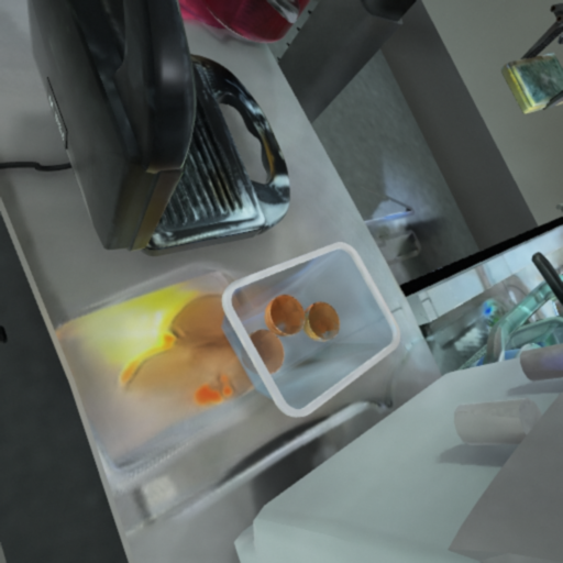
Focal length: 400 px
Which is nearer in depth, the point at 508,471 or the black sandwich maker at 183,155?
the point at 508,471

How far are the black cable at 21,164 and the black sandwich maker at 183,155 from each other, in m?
approx. 0.215 m

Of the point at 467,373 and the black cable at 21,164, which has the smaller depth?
the black cable at 21,164

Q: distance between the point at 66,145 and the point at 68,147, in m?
approx. 0.003 m

